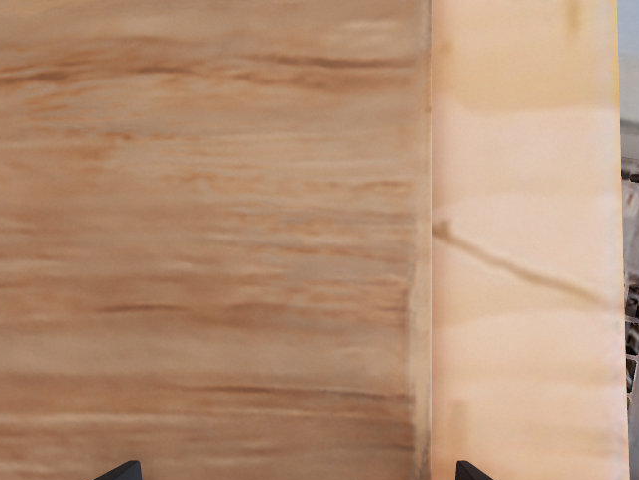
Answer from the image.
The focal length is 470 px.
### Which is further off, pixel (x=477, y=282) or pixel (x=621, y=87)?
Pixel (x=621, y=87).

### Which is further off, pixel (x=77, y=71) or pixel (x=304, y=293)?
Pixel (x=77, y=71).

### Please tell me the depth of pixel (x=370, y=211) as seen from the camera. Give it in millimeters.
Around 147 mm.

### Report the depth value at pixel (x=227, y=30). Give it in millimeters.
Around 163 mm.

### Say the depth of pixel (x=222, y=204). Give it in millimeters.
Around 155 mm.

### How far is pixel (x=304, y=293) to pixel (x=77, y=71), in millimeters?
Around 114 mm.

